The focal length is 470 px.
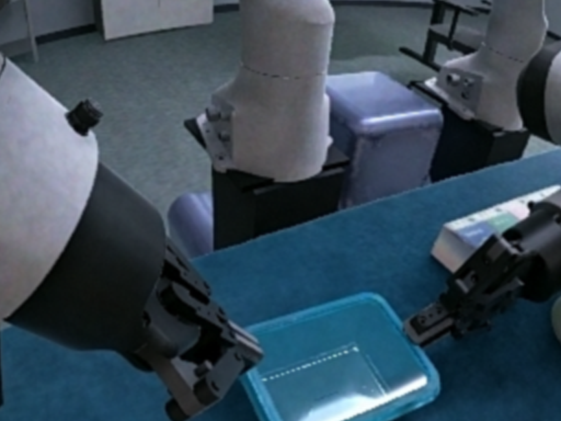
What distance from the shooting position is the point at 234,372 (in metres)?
0.215

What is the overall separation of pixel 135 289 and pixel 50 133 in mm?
66

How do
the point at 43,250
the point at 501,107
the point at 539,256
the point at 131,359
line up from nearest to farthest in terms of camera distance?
the point at 43,250 < the point at 131,359 < the point at 539,256 < the point at 501,107

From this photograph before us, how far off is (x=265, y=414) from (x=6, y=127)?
249 mm

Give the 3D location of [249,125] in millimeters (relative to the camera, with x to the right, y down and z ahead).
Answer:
(-38, -106, 578)

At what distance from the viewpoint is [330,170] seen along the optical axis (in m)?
0.650

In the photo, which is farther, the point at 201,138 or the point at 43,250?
the point at 201,138

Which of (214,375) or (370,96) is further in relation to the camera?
(370,96)

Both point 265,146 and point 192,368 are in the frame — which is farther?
point 265,146

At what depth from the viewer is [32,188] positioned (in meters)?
0.123

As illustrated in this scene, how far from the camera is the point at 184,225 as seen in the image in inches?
42.43

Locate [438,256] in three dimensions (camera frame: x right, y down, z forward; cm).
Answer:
(18.2, 4.9, 51.6)

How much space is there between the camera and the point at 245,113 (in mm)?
572

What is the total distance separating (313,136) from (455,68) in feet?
1.466

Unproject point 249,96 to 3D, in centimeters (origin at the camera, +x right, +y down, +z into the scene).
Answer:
(-3.7, -14.1, 56.7)

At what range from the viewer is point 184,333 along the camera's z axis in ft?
0.652

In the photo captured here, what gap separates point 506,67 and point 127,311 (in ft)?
2.709

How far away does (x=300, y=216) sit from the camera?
0.660 meters

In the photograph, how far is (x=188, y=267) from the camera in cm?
26.4

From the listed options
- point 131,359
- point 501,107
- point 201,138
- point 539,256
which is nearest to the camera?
point 131,359

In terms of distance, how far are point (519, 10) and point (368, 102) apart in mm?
325

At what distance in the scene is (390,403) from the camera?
306mm
